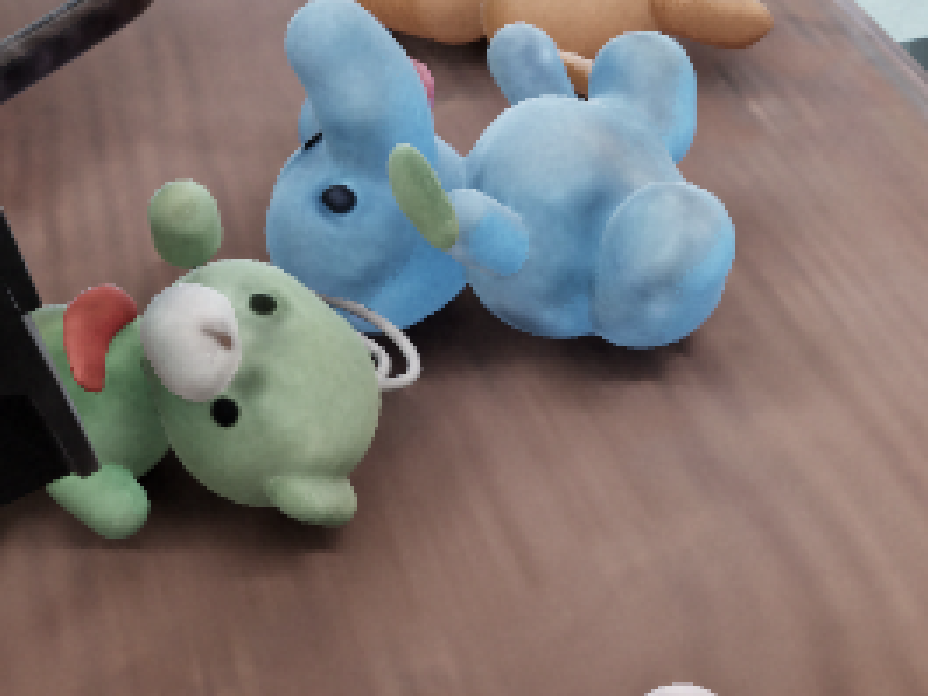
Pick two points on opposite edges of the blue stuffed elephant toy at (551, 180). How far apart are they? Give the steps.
True size ≈ 6.7 cm
Endpoints: (291, 154), (713, 197)
Size in pixels = √((713 - 291)² + (197 - 154)²) = 424 px
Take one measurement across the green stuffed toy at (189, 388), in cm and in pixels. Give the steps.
True size ≈ 4.9 cm
Endpoints: (70, 302), (356, 509)
Size in pixels = √((356 - 70)² + (509 - 302)²) = 353 px
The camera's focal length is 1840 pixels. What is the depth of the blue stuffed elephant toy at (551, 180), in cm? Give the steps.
Distance = focal length · true size / size in pixels = 1840 · 6.7 / 424 = 29.1 cm
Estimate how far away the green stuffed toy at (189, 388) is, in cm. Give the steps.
Distance = focal length · true size / size in pixels = 1840 · 4.9 / 353 = 25.5 cm
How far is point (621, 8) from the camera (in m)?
0.35
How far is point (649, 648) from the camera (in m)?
0.24
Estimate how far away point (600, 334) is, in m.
0.29
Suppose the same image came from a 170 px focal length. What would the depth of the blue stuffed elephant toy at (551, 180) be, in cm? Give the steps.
Distance = focal length · true size / size in pixels = 170 · 6.7 / 424 = 2.7 cm
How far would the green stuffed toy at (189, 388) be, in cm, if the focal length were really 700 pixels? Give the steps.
Distance = focal length · true size / size in pixels = 700 · 4.9 / 353 = 9.7 cm
